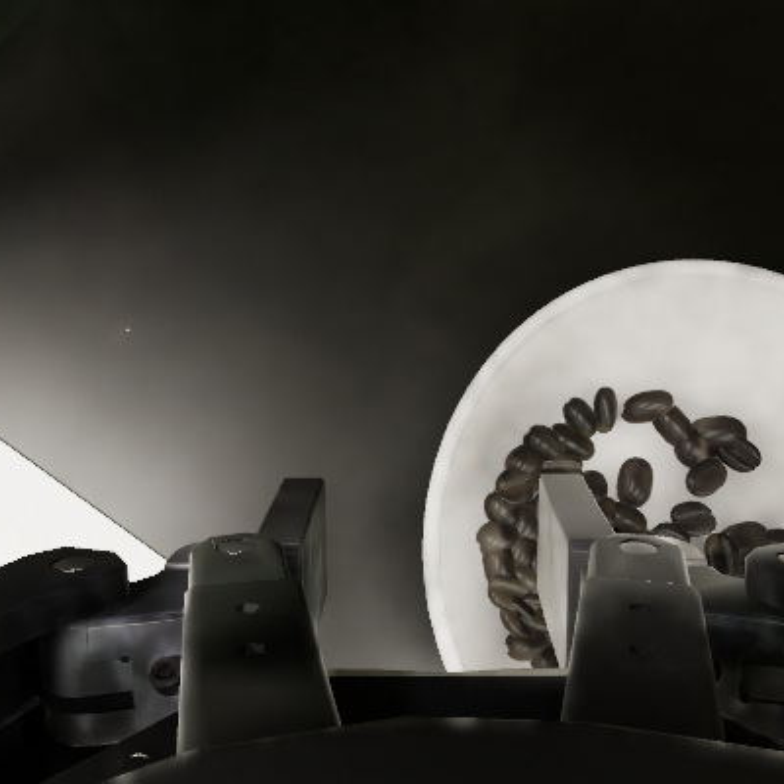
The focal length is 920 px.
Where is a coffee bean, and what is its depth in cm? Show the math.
Pixel: (630, 485)
Edges: (631, 505), (639, 456)
Size in the image = sqrt((639 - 631)^2 + (505 - 456)^2) = 50 px
Physical size: about 1.2 cm
Depth = focal length * physical size / size in the image = 920 * 1.2 / 50 = 22.1 cm
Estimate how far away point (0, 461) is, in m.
0.288
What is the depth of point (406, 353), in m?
0.229
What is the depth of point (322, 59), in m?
0.240
